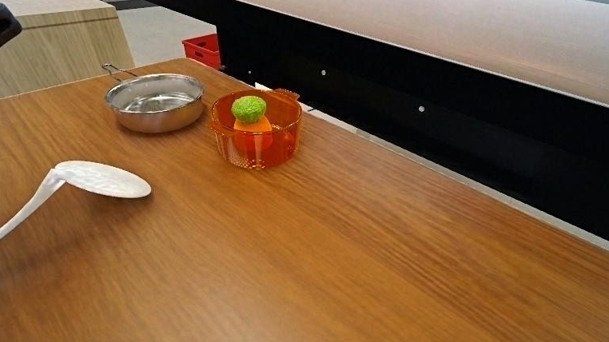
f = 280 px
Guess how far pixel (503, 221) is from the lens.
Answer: Maybe 22.8 cm.
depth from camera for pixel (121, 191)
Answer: The depth is 19.4 cm.
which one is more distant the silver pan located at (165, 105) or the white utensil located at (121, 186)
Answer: The silver pan, I'd say.
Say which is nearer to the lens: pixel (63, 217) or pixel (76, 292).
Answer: It's pixel (76, 292).
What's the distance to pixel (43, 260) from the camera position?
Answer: Looks like 17.5 cm.
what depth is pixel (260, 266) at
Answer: Roughly 18.2 cm from the viewpoint.
